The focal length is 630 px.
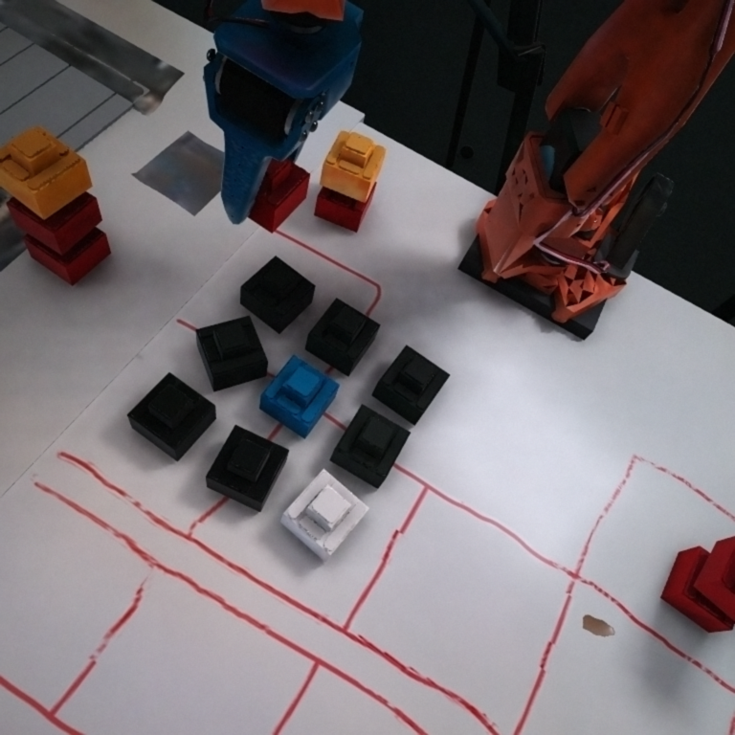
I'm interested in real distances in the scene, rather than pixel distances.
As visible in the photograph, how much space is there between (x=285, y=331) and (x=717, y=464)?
11.40 inches

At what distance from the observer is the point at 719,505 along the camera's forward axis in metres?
0.40

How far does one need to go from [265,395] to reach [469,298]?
16.2 centimetres

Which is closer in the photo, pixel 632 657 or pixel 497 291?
pixel 632 657

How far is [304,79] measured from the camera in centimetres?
24.7

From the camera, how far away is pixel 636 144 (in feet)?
0.92

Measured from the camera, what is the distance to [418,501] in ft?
1.18

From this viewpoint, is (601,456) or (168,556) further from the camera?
(601,456)

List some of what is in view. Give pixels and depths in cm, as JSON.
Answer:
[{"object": "blue block", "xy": [297, 384], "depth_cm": 34.2}, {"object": "black block", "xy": [152, 417], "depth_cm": 32.8}, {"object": "white block", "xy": [327, 504], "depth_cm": 31.6}, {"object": "yellow-orange block", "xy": [40, 170], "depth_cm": 31.0}]

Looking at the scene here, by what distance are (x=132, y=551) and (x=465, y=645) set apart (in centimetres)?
17.7

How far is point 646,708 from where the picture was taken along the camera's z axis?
0.33 metres

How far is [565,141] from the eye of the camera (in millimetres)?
319

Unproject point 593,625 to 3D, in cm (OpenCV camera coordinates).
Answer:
(12.4, 14.1, 34.7)

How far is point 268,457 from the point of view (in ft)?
1.09

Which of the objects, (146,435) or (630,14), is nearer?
(630,14)

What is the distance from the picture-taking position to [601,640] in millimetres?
343

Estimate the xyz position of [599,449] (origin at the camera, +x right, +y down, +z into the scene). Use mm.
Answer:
(145, 51, 396)

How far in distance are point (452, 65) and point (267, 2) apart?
165.2 centimetres
